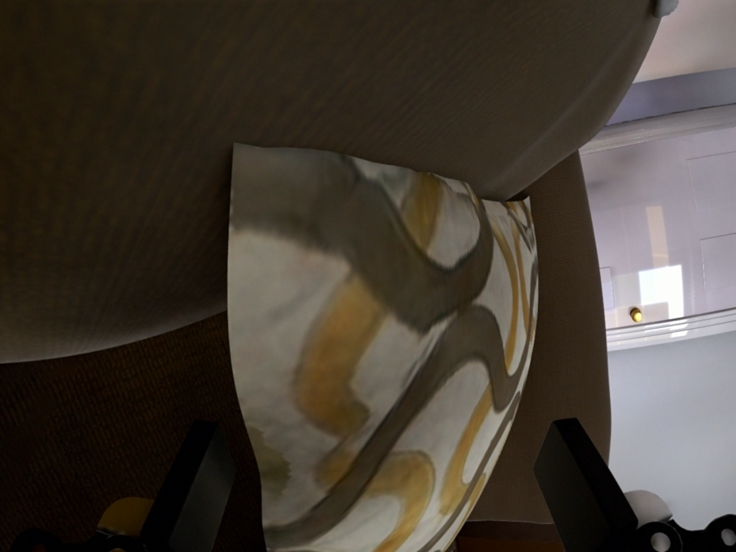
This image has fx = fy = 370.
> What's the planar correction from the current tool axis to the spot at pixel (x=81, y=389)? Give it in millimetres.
left 168 mm; down 43 mm
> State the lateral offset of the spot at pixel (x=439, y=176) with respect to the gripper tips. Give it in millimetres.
right 18 mm
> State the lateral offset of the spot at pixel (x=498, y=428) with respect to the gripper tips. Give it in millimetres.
right 75 mm
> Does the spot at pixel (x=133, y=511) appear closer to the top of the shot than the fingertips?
no
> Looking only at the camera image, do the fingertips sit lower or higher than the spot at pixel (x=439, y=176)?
lower
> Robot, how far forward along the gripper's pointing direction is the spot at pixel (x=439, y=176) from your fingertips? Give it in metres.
0.045 m
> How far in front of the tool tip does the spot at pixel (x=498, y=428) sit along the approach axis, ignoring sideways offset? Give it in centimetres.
7.9 cm
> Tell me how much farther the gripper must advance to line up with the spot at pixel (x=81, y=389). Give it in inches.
1.9 in
